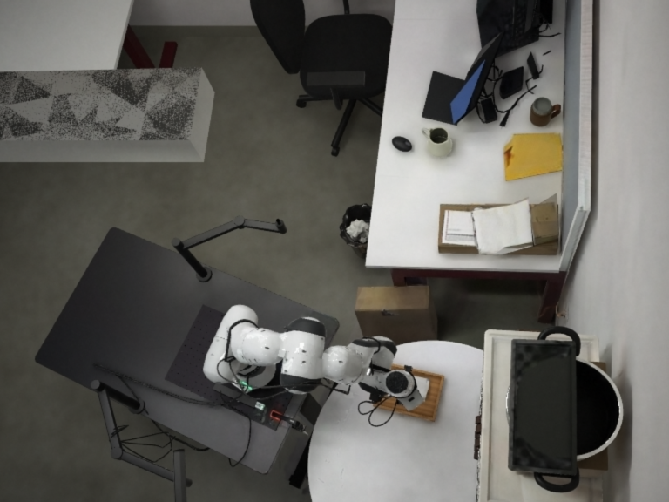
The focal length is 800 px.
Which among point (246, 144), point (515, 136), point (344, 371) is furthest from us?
point (246, 144)

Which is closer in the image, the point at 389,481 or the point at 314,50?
the point at 389,481

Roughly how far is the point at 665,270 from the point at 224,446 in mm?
1716

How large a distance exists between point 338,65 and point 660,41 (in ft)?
7.509

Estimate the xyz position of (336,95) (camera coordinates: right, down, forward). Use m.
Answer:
(0.010, -0.720, 3.704)

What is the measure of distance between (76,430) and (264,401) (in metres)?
1.533

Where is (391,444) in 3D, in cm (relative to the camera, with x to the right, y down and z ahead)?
(20.7, 70.2, 291.6)

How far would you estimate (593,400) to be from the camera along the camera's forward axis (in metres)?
1.928

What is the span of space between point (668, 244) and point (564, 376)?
43.2 cm

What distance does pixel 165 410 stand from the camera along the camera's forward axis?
285.9cm

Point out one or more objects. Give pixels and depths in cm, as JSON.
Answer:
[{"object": "long carton", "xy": [457, 249], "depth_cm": 309.5}, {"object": "dark flat tray", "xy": [530, 418], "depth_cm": 182.2}, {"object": "small carton", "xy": [539, 218], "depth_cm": 301.0}, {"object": "white mailer", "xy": [493, 222], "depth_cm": 306.0}, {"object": "yellow envelope", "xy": [536, 154], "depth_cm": 323.6}]

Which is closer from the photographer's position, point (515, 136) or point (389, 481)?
point (389, 481)

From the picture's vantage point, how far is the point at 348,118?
419.6cm

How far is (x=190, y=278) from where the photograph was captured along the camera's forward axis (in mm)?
3041

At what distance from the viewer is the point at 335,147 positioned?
13.742 ft

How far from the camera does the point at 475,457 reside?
2.694 metres

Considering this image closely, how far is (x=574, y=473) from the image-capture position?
175.8 centimetres

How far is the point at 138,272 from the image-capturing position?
3084 mm
